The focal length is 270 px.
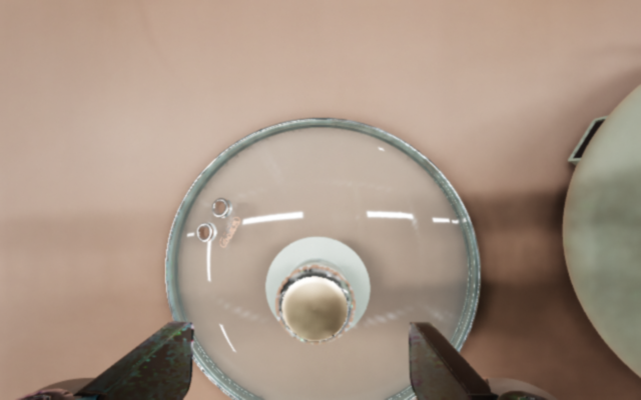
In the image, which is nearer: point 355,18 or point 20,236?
point 355,18

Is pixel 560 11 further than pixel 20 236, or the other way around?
pixel 20 236

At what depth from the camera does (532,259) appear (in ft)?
0.684

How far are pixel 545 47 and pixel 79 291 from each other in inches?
16.11

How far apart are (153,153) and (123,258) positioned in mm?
89

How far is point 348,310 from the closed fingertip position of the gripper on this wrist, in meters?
0.058

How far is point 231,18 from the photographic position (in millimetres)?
209

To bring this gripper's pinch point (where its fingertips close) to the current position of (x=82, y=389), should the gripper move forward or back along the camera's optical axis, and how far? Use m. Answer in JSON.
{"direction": "back", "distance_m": 0.044}

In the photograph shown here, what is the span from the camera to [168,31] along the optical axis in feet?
0.693

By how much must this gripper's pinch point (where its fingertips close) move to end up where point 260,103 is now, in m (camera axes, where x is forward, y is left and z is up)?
(0.112, 0.041, 0.126)

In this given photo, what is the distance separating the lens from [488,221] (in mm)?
208

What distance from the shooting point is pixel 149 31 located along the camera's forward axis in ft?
0.695

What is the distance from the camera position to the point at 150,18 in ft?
0.693

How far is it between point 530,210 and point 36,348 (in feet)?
1.359

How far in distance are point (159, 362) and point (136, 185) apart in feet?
0.614

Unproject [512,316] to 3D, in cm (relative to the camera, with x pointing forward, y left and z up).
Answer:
(21.1, -14.8, -9.0)

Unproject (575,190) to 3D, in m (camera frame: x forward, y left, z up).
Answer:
(0.176, -0.164, 0.006)

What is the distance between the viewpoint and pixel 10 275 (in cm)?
22.7

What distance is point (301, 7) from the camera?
0.676 feet

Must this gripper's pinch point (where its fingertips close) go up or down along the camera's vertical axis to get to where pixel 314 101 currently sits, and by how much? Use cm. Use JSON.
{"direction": "up", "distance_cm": 12.7}

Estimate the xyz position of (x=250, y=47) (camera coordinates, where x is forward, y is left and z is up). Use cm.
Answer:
(20.9, 5.3, 11.7)

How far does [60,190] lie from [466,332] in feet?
1.111

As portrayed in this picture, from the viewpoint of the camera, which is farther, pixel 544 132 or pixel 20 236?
pixel 20 236

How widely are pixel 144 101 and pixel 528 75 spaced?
29.2 cm

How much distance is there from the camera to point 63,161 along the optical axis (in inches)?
8.67
